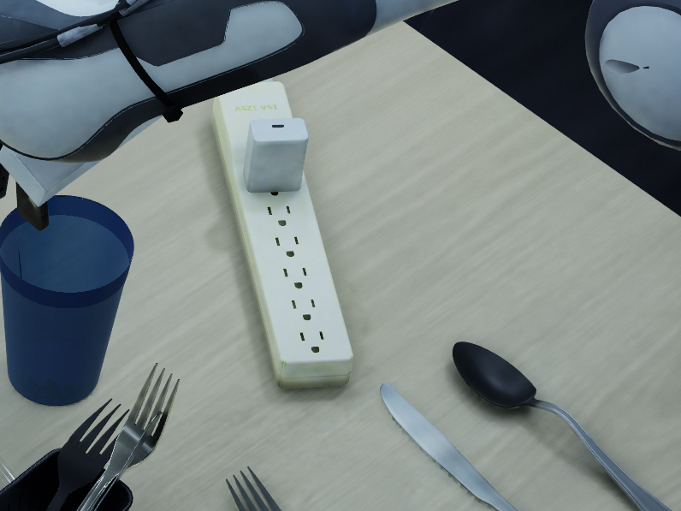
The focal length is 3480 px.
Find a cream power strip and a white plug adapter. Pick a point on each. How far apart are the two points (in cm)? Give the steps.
Cream power strip: at (287, 308), depth ≈ 225.5 cm
White plug adapter: at (263, 148), depth ≈ 230.0 cm
Gap in the image plane ≈ 10.5 cm
Depth gap = 230.0 - 225.5 = 4.5 cm
Straight-line distance = √(gap in the image plane² + depth gap²) = √(10.5² + 4.5²) = 11.4 cm
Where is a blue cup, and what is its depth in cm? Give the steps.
Position in the image: (82, 264)
Edges: (65, 195), (65, 404)
Size in pixels = 404 - 195 = 209 px
Physical size ≈ 13.4 cm
Depth = focal length × physical size / size in pixels = 3480 × 13.4 / 209 = 223.1 cm
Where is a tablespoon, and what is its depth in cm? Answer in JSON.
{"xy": [488, 376], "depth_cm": 226.3}
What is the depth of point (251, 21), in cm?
169.6
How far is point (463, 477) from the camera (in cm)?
219.7
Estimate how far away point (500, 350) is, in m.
2.283
